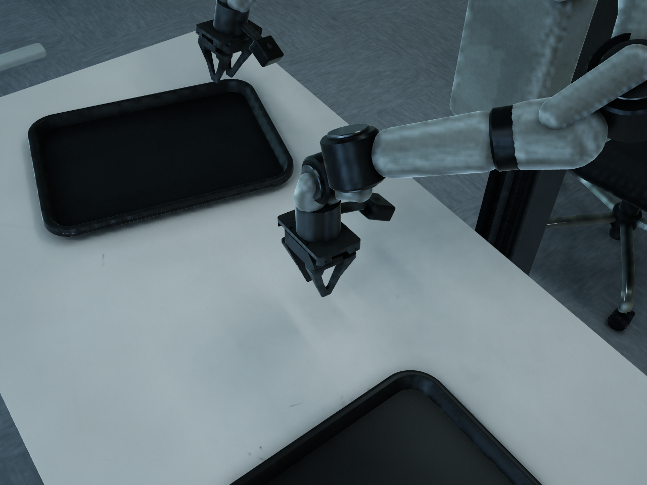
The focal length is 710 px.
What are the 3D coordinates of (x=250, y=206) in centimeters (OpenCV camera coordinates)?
(-12.1, -6.0, 117.7)

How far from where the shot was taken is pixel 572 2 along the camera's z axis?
934 millimetres

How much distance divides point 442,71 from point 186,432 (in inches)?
83.90

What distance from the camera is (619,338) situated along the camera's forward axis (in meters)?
1.90

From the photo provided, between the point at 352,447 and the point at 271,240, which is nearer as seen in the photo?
the point at 352,447

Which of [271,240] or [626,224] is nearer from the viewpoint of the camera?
[271,240]

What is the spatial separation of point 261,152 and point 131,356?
448mm

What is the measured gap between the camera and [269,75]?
1.43 meters

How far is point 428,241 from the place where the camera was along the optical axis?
113.1 centimetres

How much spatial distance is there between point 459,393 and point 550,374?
131 millimetres

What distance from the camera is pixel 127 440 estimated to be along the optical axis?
2.923 feet

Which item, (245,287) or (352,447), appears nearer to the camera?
(352,447)

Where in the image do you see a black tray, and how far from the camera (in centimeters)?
(80, 163), 122.4 centimeters

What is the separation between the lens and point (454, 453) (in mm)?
883

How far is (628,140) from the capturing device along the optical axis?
0.69 metres

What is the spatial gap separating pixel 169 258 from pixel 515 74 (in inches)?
23.13

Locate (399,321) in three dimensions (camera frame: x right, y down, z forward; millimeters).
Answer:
(109, 114, 1024)

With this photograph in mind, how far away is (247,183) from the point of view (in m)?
1.20
